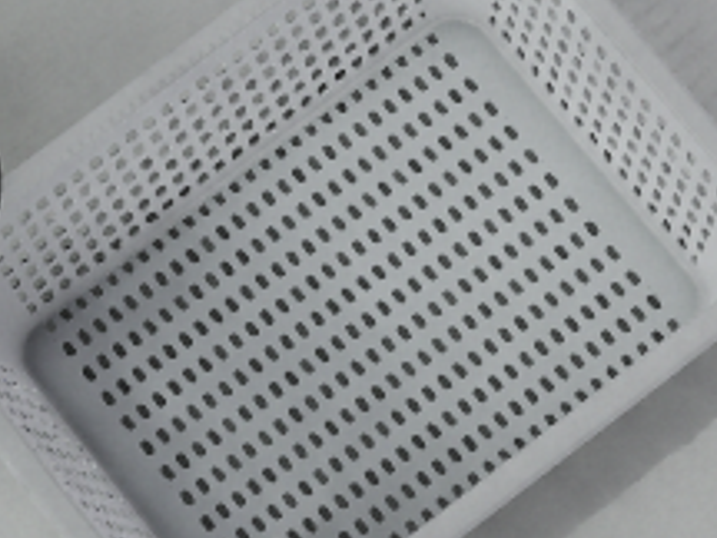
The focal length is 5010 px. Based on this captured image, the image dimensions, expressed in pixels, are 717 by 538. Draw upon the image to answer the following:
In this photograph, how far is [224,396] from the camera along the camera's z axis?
238.6cm

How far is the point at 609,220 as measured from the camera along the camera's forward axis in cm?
239.8

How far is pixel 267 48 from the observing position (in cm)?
236.5

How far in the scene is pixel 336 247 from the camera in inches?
94.67

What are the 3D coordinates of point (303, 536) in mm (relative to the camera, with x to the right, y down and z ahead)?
(-26, 126, 2362)

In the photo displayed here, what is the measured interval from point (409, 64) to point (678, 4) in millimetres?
135

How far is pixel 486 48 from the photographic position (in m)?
2.43

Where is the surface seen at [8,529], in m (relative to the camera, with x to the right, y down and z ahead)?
(-0.167, 0.124, 2.387)

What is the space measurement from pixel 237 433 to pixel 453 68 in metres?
0.21

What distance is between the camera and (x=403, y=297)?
240.6 cm

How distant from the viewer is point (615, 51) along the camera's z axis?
232.6 cm

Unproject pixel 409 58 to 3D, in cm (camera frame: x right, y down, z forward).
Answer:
(2.5, -10.2, 243.1)

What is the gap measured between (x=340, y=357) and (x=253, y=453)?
0.202 ft

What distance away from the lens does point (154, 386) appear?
2.39 metres

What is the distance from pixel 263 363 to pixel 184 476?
0.07m

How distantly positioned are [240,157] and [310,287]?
7.2 cm

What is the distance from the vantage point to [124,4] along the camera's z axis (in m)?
2.46
